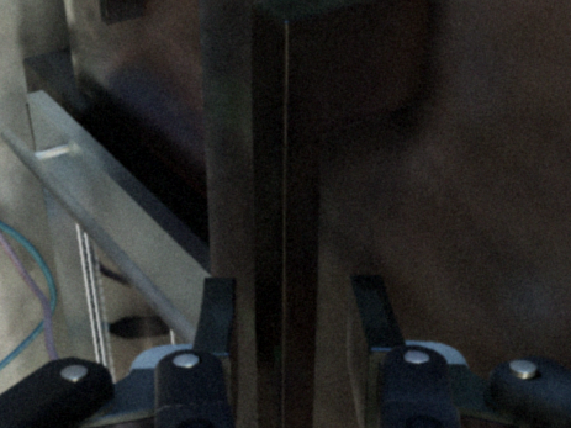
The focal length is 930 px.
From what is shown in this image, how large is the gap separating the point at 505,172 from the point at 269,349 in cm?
6.3

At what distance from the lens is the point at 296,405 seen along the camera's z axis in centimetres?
20.2

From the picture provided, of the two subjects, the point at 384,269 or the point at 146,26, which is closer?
the point at 384,269

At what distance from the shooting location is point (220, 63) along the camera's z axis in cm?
24.0

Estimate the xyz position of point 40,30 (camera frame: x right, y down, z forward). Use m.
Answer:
(-0.251, -0.188, 0.943)

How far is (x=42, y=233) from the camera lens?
106.5 cm

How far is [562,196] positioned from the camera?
0.512 feet

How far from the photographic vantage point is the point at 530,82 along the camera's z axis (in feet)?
0.504

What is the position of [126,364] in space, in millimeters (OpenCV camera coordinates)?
(-154, 145, 893)

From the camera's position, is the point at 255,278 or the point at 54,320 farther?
the point at 54,320

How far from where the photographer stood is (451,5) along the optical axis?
0.163 metres

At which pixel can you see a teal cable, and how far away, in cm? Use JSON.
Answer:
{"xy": [41, 295], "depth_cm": 93.2}

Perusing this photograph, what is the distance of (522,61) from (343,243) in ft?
0.253

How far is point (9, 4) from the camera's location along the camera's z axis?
0.910 meters

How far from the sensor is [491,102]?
163mm

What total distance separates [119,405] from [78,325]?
0.846 meters

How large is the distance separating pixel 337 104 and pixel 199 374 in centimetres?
5.3

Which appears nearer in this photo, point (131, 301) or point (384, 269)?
point (384, 269)
